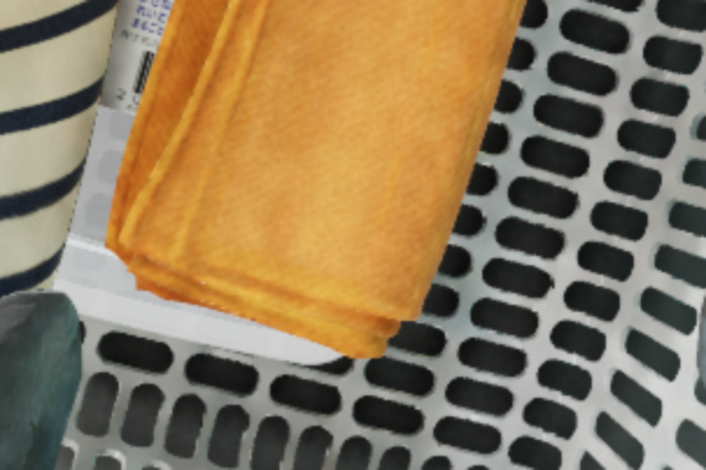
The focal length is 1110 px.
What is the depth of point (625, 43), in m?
0.377
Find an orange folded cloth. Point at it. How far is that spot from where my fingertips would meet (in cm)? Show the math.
Where the fingertips would meet: at (406, 337), depth: about 11.5 cm
Orange folded cloth: at (238, 194), depth: about 25.7 cm
Ahead = object depth - fingertip depth = 25.7 - 11.5 = 14.2 cm
Right of the fingertips: about -2.6 cm
Down from the fingertips: about -2.2 cm
Distance = sqrt(ahead^2 + right^2 + down^2) = sqrt(14.2^2 + (-2.6)^2 + (-2.2)^2) = 14.6 cm
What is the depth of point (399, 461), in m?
0.391
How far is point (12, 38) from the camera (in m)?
0.229
